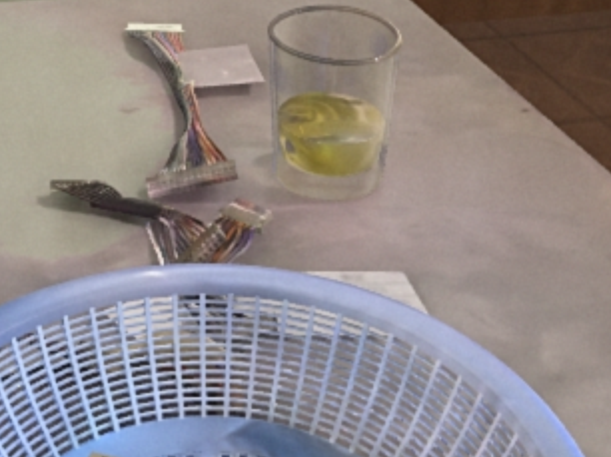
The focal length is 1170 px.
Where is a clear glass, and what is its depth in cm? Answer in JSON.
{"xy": [338, 70], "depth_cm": 45.6}
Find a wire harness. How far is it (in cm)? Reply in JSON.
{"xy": [94, 186], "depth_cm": 46.9}
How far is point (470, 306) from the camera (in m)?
0.434
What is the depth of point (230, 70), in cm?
58.0
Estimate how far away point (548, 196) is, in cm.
50.8
